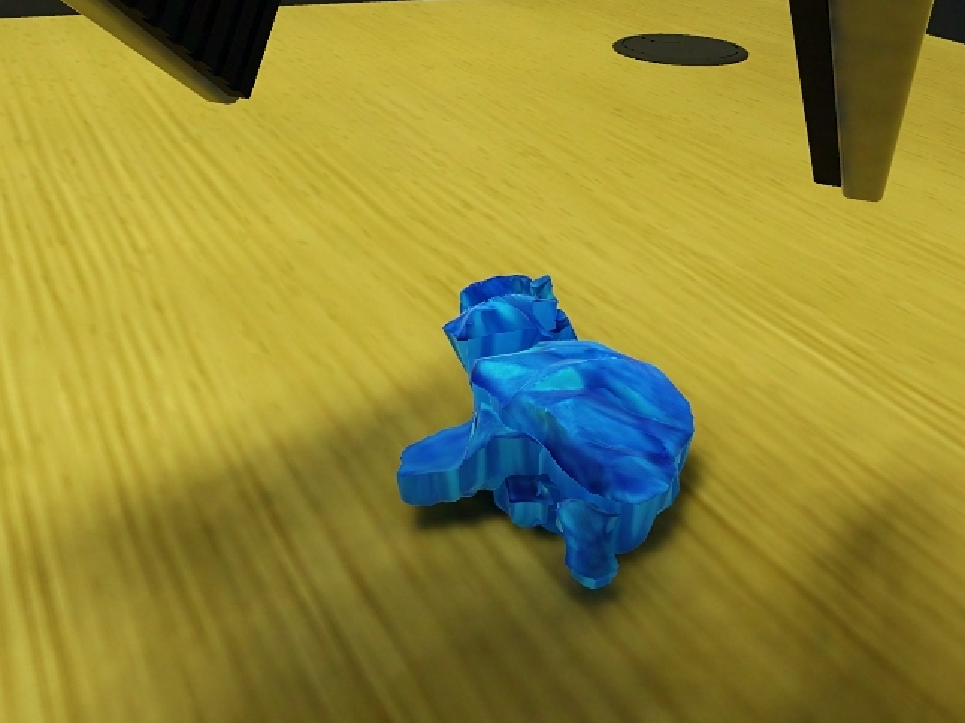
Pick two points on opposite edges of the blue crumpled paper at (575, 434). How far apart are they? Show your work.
True span ≈ 3.5 cm
Opposite edges: (470, 386), (679, 483)
Apparent span = √((679 - 470)² + (483 - 386)²) = 230 px
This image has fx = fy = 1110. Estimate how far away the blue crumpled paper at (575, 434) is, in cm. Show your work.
Distance from the camera = focal length · true span / apparent span = 1110 · 3.5 / 230 = 16.9 cm
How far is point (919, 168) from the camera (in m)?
0.34
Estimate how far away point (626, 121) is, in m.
0.37
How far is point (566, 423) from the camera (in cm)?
15.6
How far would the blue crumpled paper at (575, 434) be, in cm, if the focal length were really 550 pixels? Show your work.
Distance from the camera = focal length · true span / apparent span = 550 · 3.5 / 230 = 8.4 cm
